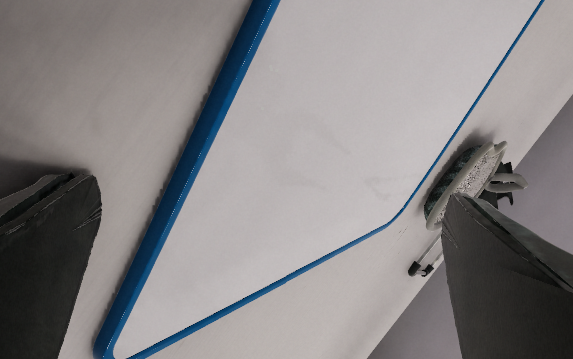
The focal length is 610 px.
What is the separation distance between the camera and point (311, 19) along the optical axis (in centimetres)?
17.9

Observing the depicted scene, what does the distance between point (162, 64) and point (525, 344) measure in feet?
0.324

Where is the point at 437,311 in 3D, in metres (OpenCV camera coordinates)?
(0.264, 0.230, 1.076)

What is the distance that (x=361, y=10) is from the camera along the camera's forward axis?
20.1 cm

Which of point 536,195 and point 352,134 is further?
point 536,195

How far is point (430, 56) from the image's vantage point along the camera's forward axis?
0.935 ft

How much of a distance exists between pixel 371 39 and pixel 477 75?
18.2 centimetres

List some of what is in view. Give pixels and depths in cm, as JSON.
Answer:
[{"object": "grey dish sponge", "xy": [480, 166], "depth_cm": 54.9}, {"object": "whiteboard", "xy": [358, 39], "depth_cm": 21.2}]

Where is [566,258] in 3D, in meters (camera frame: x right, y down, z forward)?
(0.047, 0.013, 0.104)

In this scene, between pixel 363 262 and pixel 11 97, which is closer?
pixel 11 97

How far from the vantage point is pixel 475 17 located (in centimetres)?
30.3

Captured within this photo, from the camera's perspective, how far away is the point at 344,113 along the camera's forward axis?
244 mm

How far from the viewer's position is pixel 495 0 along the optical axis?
312mm

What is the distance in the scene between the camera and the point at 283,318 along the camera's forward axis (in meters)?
0.396

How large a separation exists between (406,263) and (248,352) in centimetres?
34.8

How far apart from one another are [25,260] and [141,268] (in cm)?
7.9

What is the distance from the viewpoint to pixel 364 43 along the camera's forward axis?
0.218m

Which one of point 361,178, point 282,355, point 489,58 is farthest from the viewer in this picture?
point 282,355
